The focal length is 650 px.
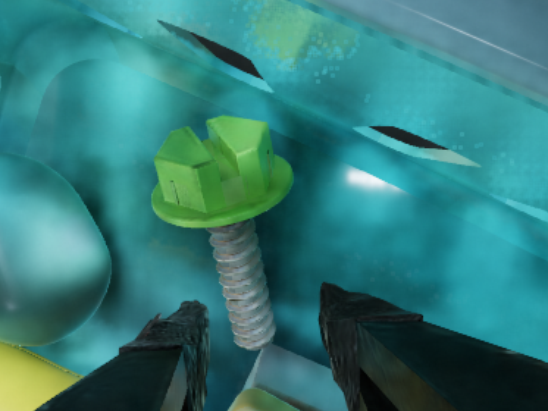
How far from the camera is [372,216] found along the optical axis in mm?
165

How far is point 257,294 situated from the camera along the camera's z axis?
163mm

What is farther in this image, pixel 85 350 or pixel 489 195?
pixel 85 350

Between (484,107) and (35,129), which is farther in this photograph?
(35,129)

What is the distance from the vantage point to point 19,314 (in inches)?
5.59

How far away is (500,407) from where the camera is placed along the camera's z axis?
0.080m

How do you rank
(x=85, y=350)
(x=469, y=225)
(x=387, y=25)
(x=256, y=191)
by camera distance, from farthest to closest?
(x=85, y=350), (x=469, y=225), (x=256, y=191), (x=387, y=25)

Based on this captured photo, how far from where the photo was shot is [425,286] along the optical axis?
169mm

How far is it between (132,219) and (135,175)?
13 millimetres

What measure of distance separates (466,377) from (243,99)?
0.301 feet

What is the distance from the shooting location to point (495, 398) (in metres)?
0.083

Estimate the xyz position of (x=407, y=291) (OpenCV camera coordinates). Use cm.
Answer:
(3.4, 2.2, 17.0)

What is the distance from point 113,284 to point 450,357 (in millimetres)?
110

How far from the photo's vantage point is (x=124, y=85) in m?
0.163

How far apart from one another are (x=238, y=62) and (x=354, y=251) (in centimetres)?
5.6

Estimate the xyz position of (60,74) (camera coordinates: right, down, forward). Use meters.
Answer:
(-0.054, -0.033, 0.165)

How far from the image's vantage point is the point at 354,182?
0.163 meters
